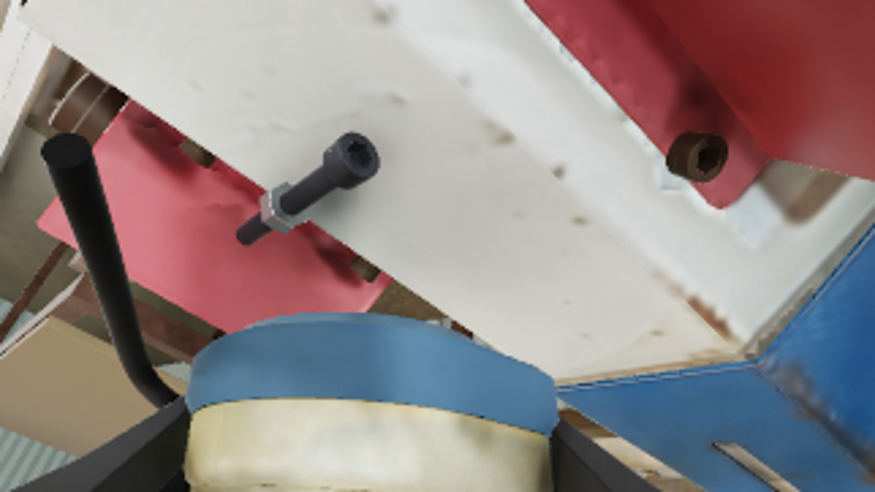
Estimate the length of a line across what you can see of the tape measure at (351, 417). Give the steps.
Actual size ≈ 6.0 cm
Opposite edges: (187, 406), (551, 432)
Size in pixels = √((551 - 187)² + (432 - 406)²) = 365 px
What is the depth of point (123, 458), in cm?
7.7
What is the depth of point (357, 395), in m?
0.077
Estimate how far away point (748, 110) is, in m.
0.103
